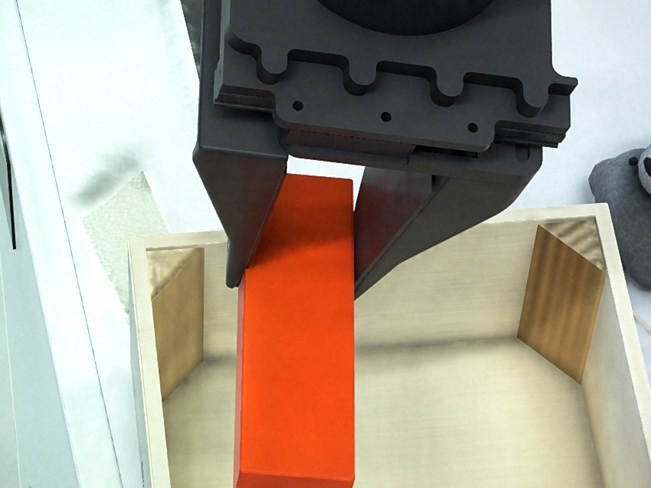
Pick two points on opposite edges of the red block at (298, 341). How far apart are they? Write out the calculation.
Actual size ≈ 2.9 cm
Edges: (236, 340), (354, 343)
Size in pixels = √((354 − 236)² + (343 − 340)²) = 118 px
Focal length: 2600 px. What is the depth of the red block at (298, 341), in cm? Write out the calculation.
Distance from the camera = focal length × actual size ÷ size in pixels = 2600 × 2.9 ÷ 118 = 63.9 cm
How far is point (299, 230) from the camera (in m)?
0.65
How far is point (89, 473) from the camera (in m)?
0.73
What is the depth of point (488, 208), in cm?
60.7
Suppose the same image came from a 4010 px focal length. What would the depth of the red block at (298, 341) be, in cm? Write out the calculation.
Distance from the camera = focal length × actual size ÷ size in pixels = 4010 × 2.9 ÷ 118 = 98.6 cm
